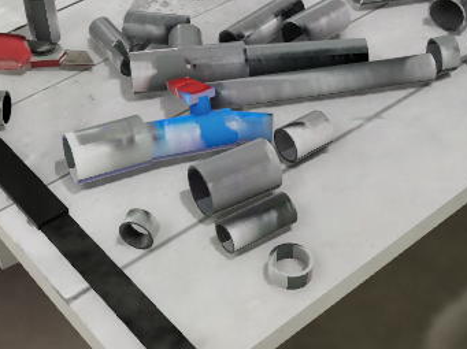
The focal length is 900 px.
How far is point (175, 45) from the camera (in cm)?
68.9
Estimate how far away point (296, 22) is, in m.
0.70
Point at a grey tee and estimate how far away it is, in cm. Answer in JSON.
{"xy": [199, 63], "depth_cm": 67.0}
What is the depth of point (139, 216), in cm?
55.8
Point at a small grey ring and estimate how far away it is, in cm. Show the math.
Location: (140, 240)
Endpoints: (123, 220), (155, 237)
Size in the image = sqrt((155 - 123)**2 + (237 - 220)**2) = 36 px
True size ~ 2.3 cm
Distance = focal length * true size / size in the image = 900 * 2.3 / 36 = 57.5 cm
